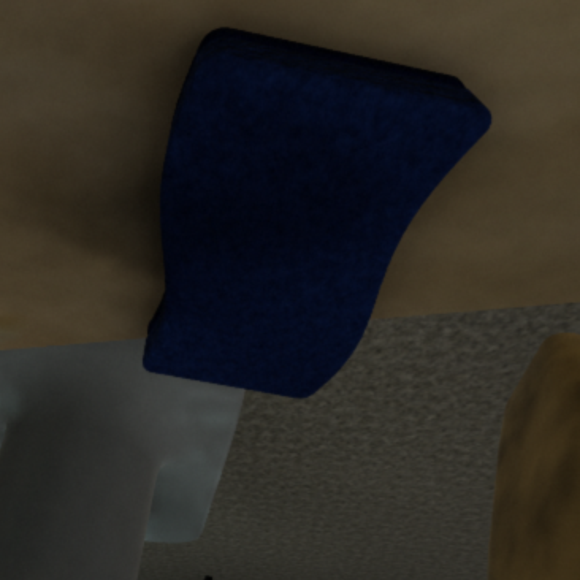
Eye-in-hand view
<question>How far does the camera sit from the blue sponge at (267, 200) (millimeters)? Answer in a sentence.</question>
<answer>Looking through the camera, the blue sponge at (267, 200) is about 122 mm away.</answer>
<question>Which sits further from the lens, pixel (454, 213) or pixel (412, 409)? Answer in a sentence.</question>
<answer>Of pixel (412, 409) and pixel (454, 213), the more remote from the camera is pixel (412, 409).</answer>
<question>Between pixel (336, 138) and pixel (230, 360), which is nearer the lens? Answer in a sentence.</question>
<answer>Between pixel (230, 360) and pixel (336, 138), the lens is nearest to pixel (336, 138).</answer>
